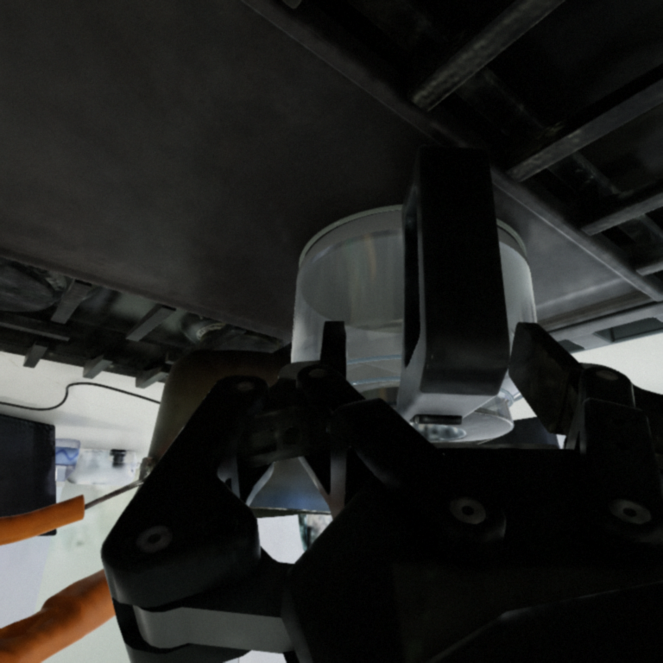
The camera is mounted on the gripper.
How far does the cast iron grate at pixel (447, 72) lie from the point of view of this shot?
15.3 cm
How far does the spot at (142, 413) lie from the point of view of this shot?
86.0 cm
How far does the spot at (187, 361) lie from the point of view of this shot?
41.4 cm
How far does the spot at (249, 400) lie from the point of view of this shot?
11.2 cm
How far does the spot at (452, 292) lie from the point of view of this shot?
14.8 cm
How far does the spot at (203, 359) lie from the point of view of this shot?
40.5 cm
